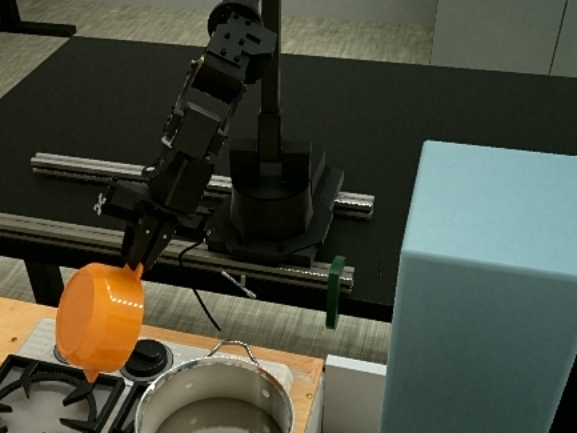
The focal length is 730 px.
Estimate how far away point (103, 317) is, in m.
0.584
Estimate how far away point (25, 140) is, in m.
1.270
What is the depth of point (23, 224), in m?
1.033
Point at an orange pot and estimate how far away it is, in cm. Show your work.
Position in the image: (105, 324)
Edge pixels: (99, 263), (99, 372)
Span in the image = 372 - 263 = 109 px
True span ≈ 9.1 cm
Depth = focal length * true span / span in the image = 730 * 9.1 / 109 = 60.9 cm
